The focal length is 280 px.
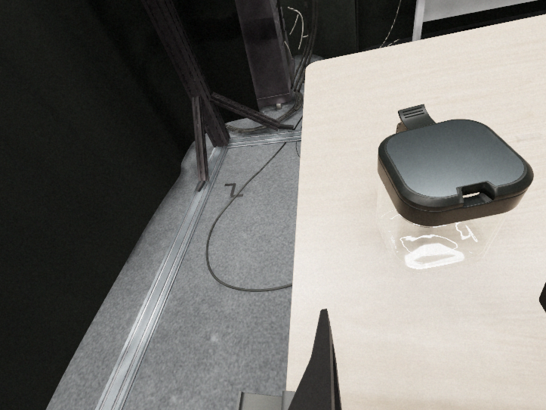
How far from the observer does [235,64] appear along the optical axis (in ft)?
4.71

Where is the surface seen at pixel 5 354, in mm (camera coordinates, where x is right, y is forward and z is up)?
(-757, 790, -422)

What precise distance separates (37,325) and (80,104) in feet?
2.50

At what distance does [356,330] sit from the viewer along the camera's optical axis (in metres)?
0.20

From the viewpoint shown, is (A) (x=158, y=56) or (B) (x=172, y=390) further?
(A) (x=158, y=56)

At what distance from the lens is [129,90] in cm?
122.3

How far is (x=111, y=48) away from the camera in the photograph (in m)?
1.13

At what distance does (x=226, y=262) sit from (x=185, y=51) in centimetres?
87.2

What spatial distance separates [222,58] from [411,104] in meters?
1.28

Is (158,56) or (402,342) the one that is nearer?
(402,342)

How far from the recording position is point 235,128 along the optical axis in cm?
160.3

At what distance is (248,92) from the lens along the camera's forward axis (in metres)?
1.54

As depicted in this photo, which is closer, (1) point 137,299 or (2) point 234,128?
(1) point 137,299

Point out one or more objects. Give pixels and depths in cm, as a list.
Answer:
- jar (459, 167): 16.7 cm

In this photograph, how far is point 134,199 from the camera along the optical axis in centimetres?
123.3

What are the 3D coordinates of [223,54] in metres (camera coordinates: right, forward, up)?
(-0.244, 1.391, 0.753)

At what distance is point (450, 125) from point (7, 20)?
1.23m

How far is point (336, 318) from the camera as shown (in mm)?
213
